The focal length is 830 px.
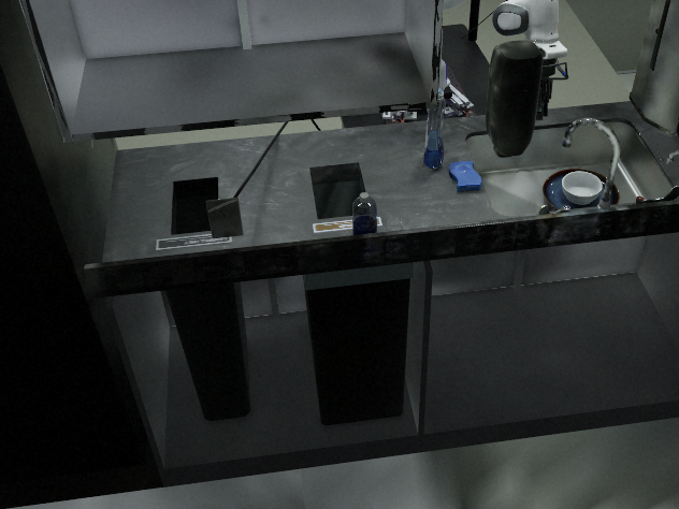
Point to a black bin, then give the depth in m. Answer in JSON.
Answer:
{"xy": [215, 365], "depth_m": 2.519}

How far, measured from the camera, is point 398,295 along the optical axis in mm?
2299

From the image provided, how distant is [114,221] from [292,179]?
501 millimetres

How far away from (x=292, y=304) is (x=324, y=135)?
0.74m

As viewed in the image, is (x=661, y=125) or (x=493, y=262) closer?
(x=661, y=125)

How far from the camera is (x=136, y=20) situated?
1912 millimetres

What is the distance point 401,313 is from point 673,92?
92.6cm

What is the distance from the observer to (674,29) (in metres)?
1.80

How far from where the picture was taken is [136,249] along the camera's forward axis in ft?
7.18

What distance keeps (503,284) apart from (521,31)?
3.624 feet

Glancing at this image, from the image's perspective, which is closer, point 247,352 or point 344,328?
point 344,328

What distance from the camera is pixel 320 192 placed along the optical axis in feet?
8.58

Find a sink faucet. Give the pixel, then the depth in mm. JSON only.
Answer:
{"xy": [611, 174], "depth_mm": 2082}

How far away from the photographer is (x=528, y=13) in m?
2.23

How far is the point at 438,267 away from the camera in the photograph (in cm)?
298.5

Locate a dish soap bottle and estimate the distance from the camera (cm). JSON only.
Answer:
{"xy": [434, 155], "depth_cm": 234.8}

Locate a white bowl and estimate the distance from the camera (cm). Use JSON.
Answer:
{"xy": [573, 185], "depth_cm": 251.5}

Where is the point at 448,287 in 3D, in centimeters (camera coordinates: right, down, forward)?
(40.1, 12.1, 306.1)

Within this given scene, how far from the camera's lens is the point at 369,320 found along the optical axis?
235.6 centimetres

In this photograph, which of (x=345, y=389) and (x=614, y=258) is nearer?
(x=345, y=389)

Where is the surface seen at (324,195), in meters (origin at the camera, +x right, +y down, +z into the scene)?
(-0.046, -0.184, 2.627)
